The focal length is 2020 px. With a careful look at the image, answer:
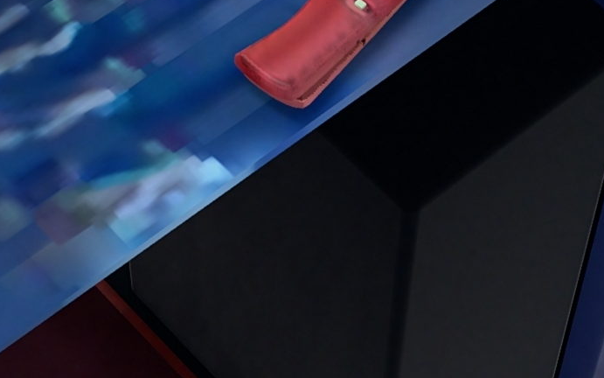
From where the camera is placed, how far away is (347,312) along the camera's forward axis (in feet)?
4.881

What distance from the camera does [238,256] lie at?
1603mm

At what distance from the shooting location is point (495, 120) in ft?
4.403

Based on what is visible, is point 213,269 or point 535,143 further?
point 213,269

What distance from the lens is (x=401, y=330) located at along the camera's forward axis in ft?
4.727

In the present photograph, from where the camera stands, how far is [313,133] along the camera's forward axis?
135.3 centimetres

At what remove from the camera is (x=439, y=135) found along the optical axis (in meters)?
1.335

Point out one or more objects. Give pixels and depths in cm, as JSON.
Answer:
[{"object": "red shell", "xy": [319, 27], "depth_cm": 110.6}]

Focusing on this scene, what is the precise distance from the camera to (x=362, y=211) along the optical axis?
1362 mm

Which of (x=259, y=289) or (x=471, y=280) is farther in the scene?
(x=259, y=289)

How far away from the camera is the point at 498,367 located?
1655 mm

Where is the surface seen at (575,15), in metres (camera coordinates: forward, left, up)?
(1.392, -0.189, 0.120)

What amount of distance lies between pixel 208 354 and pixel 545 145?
51.7 centimetres

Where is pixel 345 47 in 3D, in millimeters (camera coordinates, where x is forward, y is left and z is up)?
(1103, -24, 77)

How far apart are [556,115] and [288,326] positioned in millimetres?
340

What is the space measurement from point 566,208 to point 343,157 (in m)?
0.246

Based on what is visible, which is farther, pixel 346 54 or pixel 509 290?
pixel 509 290

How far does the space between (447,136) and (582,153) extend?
160mm
